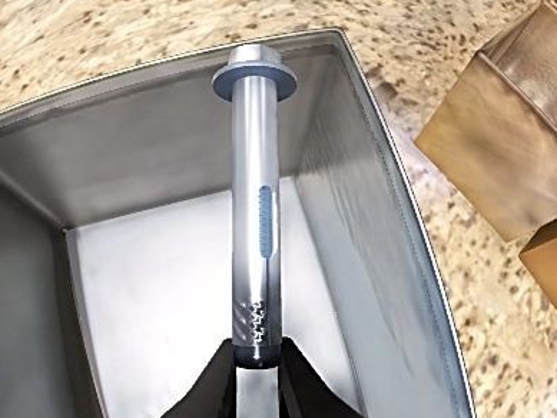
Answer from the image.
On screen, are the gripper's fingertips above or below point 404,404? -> Above
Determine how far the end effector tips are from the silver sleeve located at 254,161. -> 5.3 cm
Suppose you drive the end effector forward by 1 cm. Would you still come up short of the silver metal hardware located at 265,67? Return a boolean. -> True
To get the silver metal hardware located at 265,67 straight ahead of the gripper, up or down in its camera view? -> Up
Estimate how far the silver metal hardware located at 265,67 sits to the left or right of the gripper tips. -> Right by 0.3 cm
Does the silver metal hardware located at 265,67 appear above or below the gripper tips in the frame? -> Above
